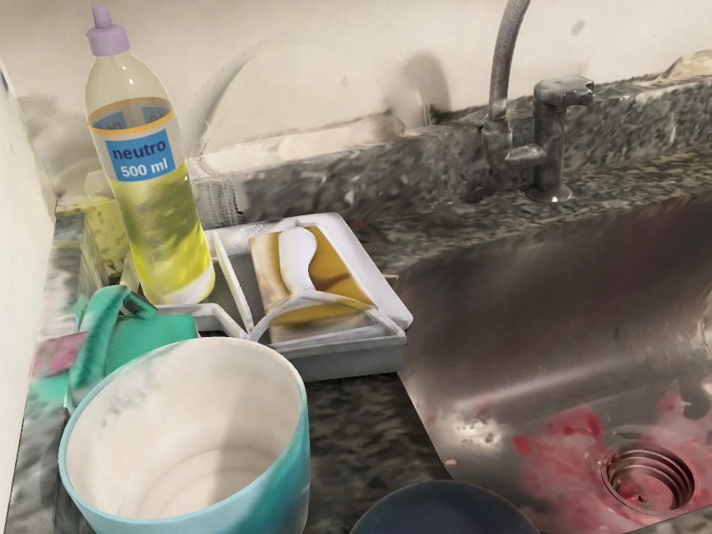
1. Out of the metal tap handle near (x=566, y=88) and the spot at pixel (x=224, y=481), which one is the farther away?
The metal tap handle near (x=566, y=88)
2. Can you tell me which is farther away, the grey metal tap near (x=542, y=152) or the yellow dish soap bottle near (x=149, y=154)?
The grey metal tap
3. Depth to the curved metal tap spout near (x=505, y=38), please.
About 22 inches
